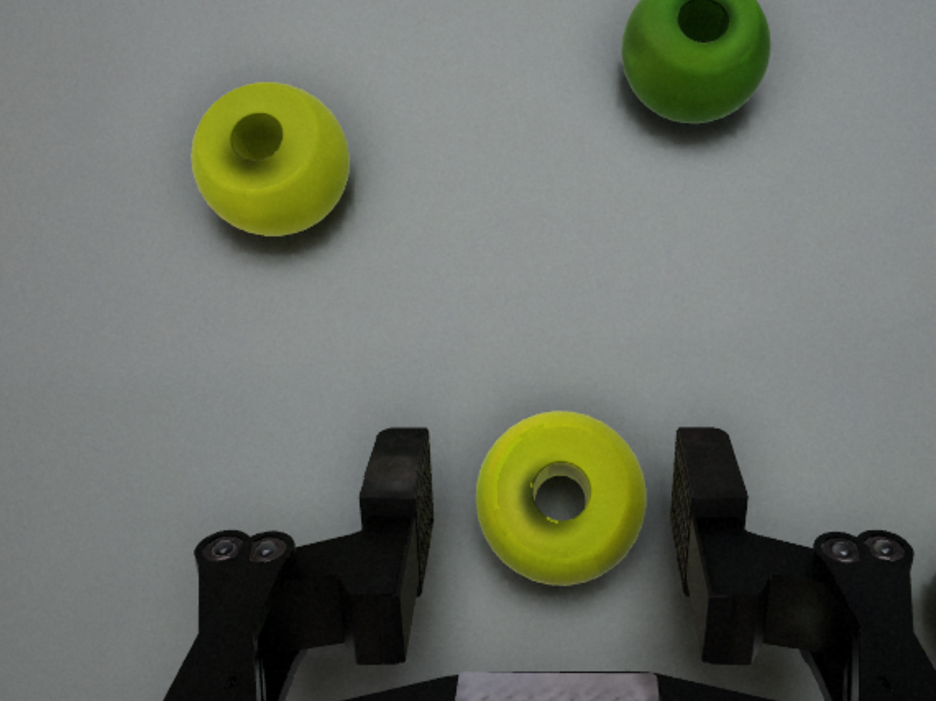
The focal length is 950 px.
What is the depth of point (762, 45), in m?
0.175
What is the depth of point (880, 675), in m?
0.104
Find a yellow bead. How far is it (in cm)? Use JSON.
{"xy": [270, 160], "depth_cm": 16.7}
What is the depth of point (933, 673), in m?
0.104
